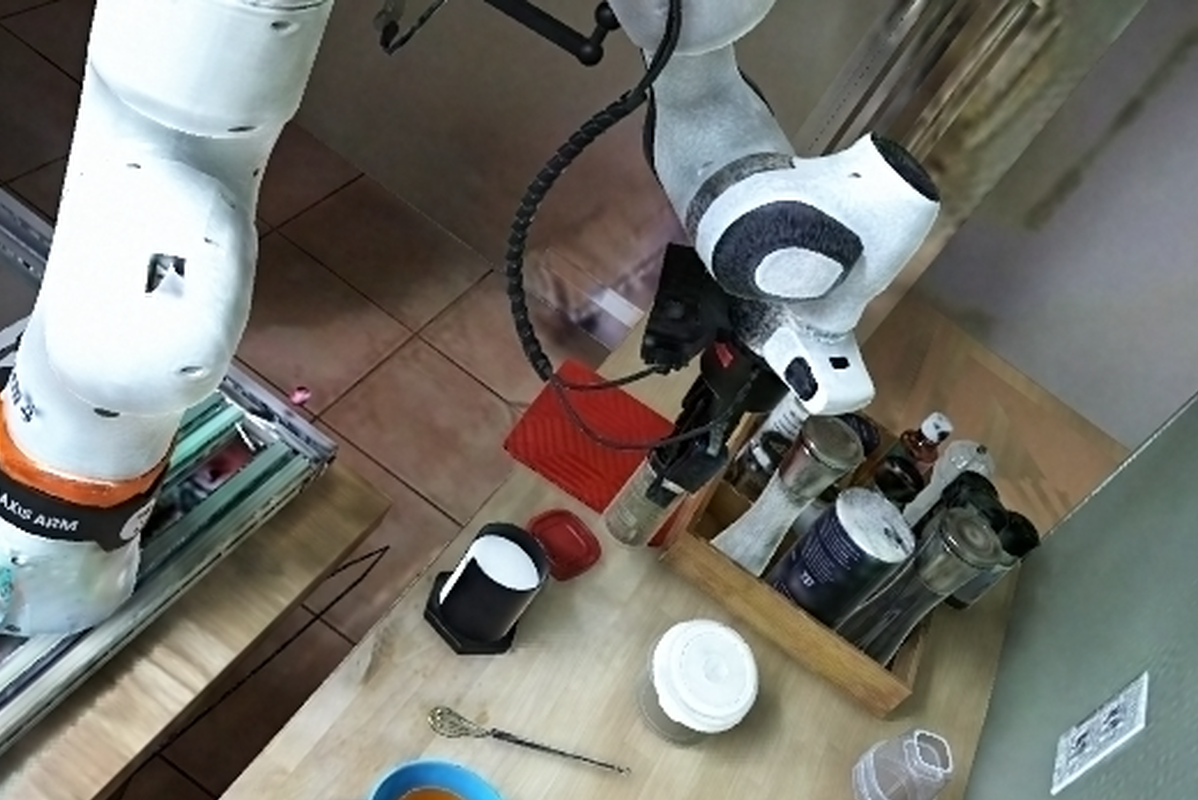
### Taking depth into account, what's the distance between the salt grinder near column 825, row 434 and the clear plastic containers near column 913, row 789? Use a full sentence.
A straight line from the salt grinder near column 825, row 434 to the clear plastic containers near column 913, row 789 would be 32 cm long.

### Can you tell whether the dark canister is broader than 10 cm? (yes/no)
no

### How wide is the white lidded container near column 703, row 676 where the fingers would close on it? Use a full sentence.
In reality, the white lidded container near column 703, row 676 is 9 cm wide.

